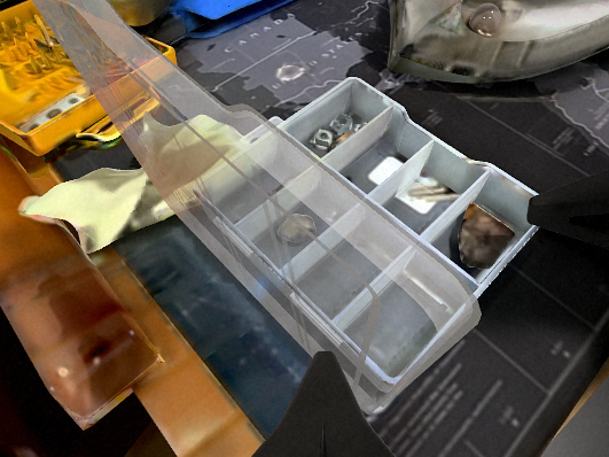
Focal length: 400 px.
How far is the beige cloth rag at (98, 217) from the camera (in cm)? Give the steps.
Real span: about 3.4 cm
Endpoints: (81, 178), (110, 243)
Span in pixels = sqrt((110 - 81)^2 + (243 - 178)^2) = 71 px
Distance from the camera = focal length * real span / span in pixels = 400 * 3.4 / 71 = 19.2 cm
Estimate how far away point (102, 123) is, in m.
0.239
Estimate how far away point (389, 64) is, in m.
0.267
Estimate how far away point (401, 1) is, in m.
0.249
